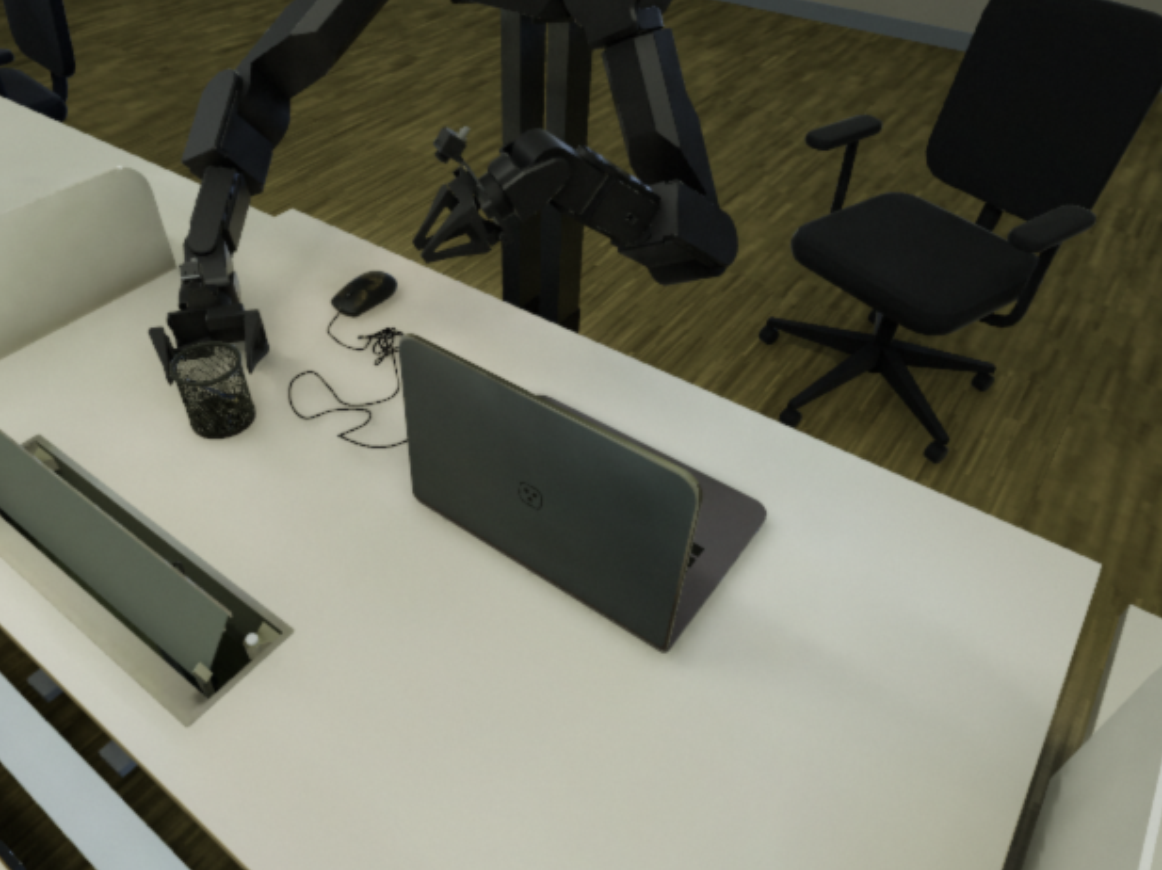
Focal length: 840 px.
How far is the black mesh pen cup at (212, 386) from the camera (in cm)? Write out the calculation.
True size ≈ 12.8 cm
Edge pixels: (198, 342), (229, 436)
Apparent size = √((229 − 198)² + (436 − 342)²) = 99 px
Depth = focal length × true size / apparent size = 840 × 12.8 / 99 = 108.6 cm
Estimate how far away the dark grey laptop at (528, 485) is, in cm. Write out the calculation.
True size ≈ 38.2 cm
Edge pixels: (407, 425), (720, 581)
Apparent size = √((720 − 407)² + (581 − 425)²) = 350 px
Depth = focal length × true size / apparent size = 840 × 38.2 / 350 = 91.7 cm
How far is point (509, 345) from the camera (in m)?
1.248
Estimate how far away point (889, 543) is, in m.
0.974
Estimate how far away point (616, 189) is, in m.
1.040
